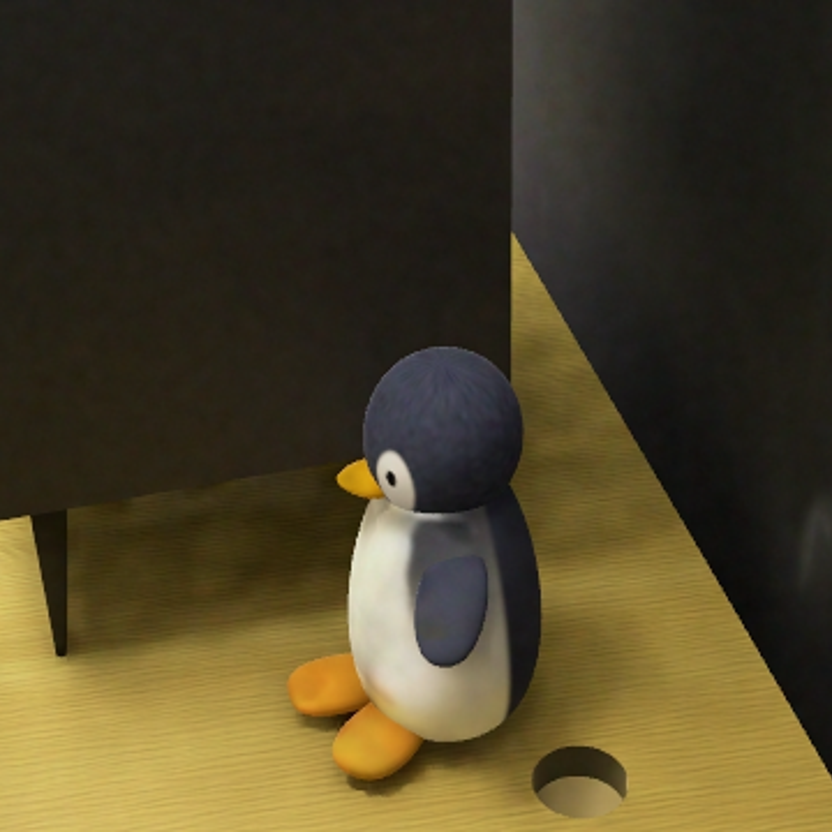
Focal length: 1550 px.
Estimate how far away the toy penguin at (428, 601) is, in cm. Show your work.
Real span ~ 24.1 cm
Edge pixels: (386, 776), (488, 360)
Span in the image = sqrt((488 - 386)**2 + (776 - 360)**2) = 428 px
Distance = focal length * real span / span in the image = 1550 * 24.1 / 428 = 87.3 cm
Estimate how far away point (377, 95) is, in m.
0.828
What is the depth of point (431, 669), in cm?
85.0
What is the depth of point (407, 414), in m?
0.822
